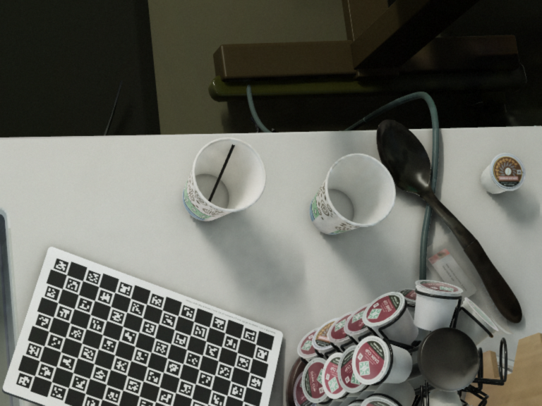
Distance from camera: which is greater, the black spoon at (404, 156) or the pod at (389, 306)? black spoon
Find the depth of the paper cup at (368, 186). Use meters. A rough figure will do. 1.9
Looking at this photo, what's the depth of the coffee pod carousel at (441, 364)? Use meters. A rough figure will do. 1.6
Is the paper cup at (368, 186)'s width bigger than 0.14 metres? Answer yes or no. no
